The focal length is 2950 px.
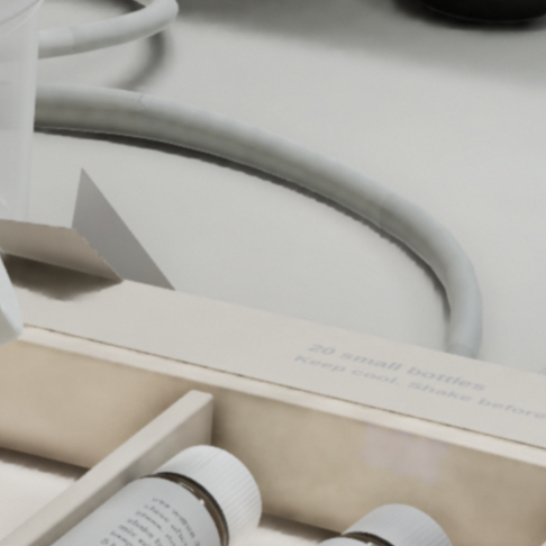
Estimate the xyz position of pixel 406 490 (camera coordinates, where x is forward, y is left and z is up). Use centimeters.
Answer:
(56.8, -2.6, -4.2)

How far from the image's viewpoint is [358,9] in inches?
33.02

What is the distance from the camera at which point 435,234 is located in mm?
699

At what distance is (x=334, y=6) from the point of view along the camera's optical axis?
84.0 centimetres

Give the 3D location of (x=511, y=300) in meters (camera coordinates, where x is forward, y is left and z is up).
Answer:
(0.691, -0.056, -0.006)

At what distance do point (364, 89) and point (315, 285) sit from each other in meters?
0.111

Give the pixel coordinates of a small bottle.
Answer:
(127, 537)

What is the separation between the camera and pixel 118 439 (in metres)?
0.600

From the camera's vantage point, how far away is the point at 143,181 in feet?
2.425

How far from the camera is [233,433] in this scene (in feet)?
1.917

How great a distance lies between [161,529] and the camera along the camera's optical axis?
0.538 m

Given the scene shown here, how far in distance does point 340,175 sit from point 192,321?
0.129 metres

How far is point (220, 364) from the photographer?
23.18 inches

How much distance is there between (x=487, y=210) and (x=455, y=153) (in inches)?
1.27

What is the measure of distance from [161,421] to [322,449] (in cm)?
3.2
